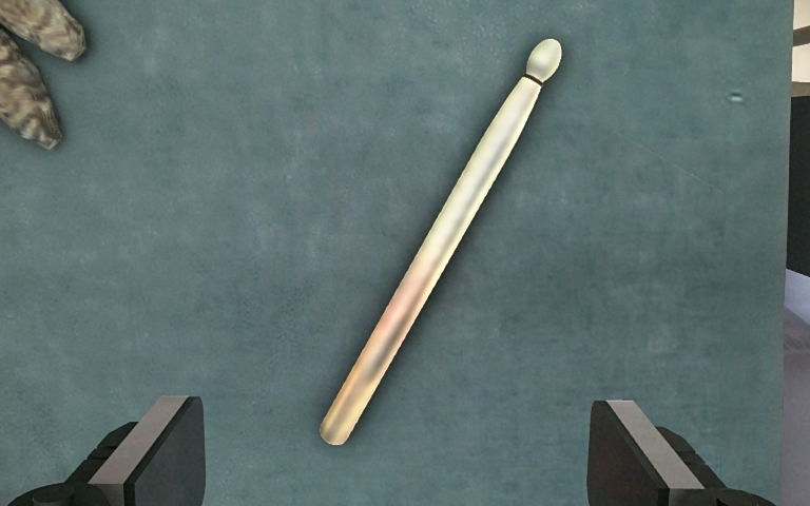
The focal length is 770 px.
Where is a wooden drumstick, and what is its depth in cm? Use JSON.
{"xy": [354, 387], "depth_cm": 40.9}
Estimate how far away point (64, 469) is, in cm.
43.6
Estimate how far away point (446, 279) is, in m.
0.41
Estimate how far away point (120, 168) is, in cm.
40.8
